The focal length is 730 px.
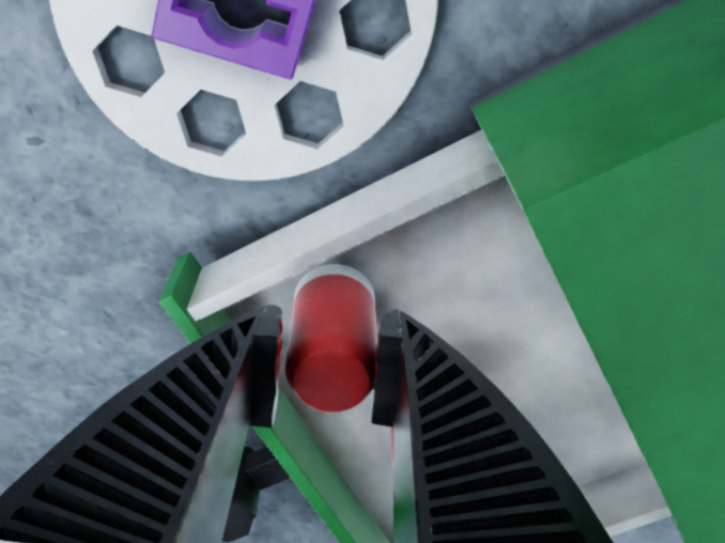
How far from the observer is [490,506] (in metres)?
0.079

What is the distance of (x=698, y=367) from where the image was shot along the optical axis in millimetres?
100

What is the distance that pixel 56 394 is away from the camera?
160 mm

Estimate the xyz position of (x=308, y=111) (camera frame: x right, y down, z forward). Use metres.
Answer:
(-0.010, -0.029, 0.129)

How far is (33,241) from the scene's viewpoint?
0.141 metres

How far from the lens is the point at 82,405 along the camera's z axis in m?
0.161

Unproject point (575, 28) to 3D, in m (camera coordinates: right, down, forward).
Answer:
(0.036, -0.041, 0.123)

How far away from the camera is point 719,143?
0.277ft

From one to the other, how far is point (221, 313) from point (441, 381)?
2.04 inches

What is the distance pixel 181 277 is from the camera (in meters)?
0.128

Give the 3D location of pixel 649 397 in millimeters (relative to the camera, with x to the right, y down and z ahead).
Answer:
(38, 17, 102)

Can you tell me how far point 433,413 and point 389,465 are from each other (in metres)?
0.071

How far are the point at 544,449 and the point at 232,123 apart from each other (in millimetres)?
77

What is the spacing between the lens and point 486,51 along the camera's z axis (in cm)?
12.5

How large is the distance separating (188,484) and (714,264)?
0.219ft

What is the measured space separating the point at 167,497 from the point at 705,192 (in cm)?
6.9

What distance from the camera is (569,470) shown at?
0.160 m
